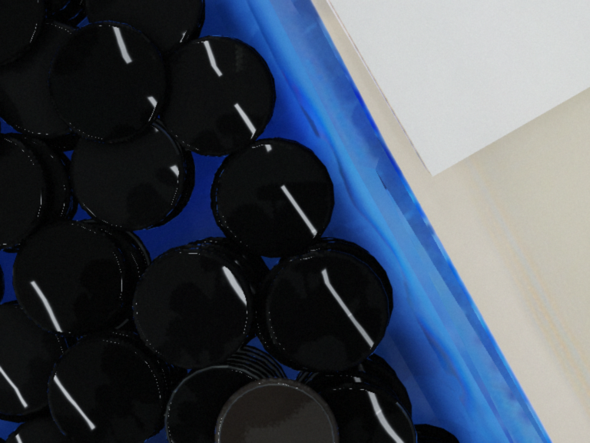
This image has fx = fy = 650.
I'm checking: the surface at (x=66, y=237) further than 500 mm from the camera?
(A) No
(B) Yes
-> A
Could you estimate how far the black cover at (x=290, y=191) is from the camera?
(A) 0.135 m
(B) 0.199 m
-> B
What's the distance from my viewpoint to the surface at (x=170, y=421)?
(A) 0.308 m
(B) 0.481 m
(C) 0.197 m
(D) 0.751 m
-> C
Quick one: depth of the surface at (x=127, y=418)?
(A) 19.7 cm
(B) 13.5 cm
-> A
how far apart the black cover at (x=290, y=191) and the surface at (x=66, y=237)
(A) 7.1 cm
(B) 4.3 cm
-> A
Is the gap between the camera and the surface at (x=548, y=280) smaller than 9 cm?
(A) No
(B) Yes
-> A
